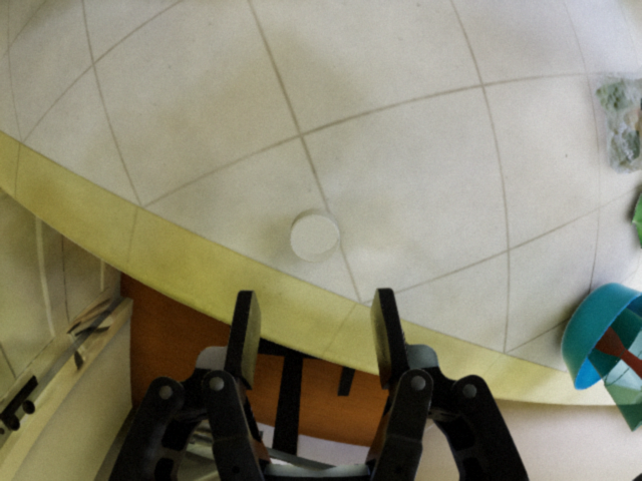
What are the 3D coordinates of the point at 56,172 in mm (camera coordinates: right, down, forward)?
(-199, -51, 138)

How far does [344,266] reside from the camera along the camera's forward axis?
16.4 centimetres

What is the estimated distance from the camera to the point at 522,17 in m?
0.102

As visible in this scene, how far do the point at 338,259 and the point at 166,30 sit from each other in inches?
6.80

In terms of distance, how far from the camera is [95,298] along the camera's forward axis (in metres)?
0.972

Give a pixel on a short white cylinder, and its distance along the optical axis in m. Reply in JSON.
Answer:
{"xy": [304, 239], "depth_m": 0.144}

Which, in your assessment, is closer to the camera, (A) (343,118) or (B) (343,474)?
(B) (343,474)

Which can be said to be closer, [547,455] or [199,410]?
[199,410]

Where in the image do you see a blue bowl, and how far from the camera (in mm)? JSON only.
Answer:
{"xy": [575, 346], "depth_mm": 164}

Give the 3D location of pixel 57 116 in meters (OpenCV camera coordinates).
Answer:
(-0.191, -0.090, 0.123)

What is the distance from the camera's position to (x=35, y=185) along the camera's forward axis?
0.458 ft

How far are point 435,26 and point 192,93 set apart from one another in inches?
5.47

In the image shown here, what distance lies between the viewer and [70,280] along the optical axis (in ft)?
2.458

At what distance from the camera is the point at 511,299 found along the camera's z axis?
176mm

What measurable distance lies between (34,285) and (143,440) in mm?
981

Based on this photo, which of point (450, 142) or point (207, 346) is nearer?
point (450, 142)

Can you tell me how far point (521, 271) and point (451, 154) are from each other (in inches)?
4.14

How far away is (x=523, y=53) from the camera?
4.43 inches

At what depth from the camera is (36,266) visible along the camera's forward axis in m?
0.540
